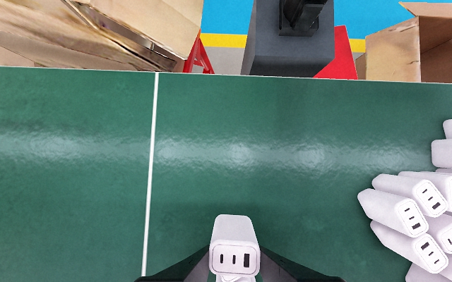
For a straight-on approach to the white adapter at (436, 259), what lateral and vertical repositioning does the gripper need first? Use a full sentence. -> Getting the TCP in line with the white adapter at (436, 259) takes 244 mm right and 33 mm down.
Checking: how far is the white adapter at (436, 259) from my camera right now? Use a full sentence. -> The white adapter at (436, 259) lies at roughly 170 mm from the camera.
